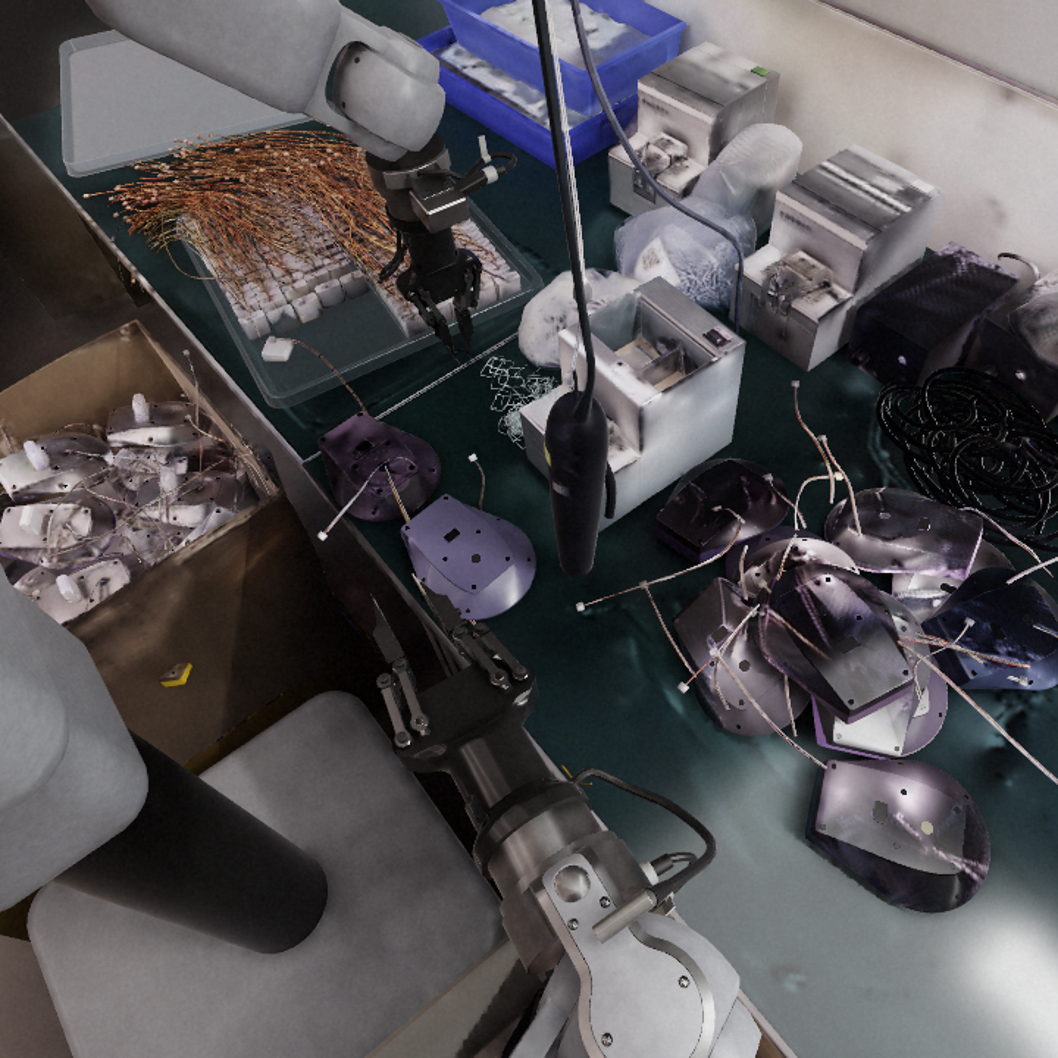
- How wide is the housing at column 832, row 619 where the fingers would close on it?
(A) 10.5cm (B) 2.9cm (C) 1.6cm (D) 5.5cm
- A
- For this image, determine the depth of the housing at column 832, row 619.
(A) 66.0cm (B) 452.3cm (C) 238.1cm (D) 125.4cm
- A
